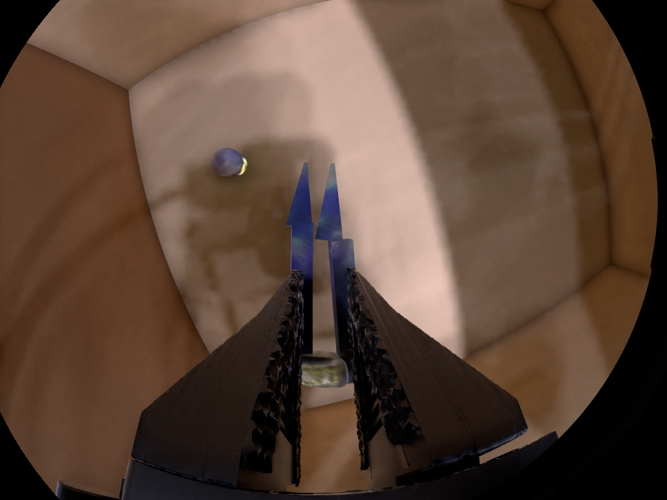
<question>Quick sanity check: pixel 316,262 more than 60 mm out from the camera?</question>
<answer>yes</answer>
<question>How far into the scene is the small purple rounded knob at 221,165, counting from the camera?</question>
<answer>121 mm</answer>
<question>How much depth separates pixel 343,480 from pixel 187,204?</question>
<answer>40 mm</answer>
<question>how far away is pixel 223,51 from the camera in this shot</question>
<answer>119 mm</answer>
